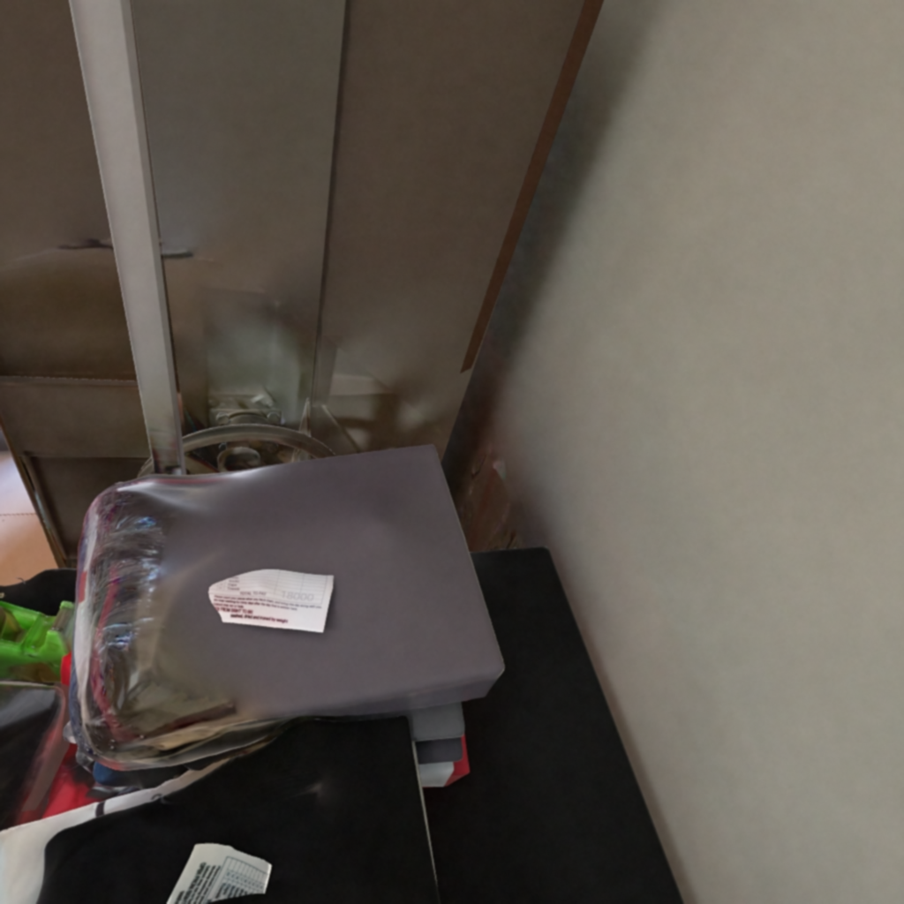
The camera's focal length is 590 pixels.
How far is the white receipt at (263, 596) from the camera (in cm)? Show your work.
Real span ≈ 9.9 cm
Edge pixels: (209, 591), (328, 603)
Span in pixels = √((328 − 209)² + (603 − 591)²) = 120 px
Depth = focal length × real span ÷ span in pixels = 590 × 9.9 ÷ 120 = 48.7 cm
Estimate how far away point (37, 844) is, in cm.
46.0
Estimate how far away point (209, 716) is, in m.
0.466
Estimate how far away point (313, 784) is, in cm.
50.0
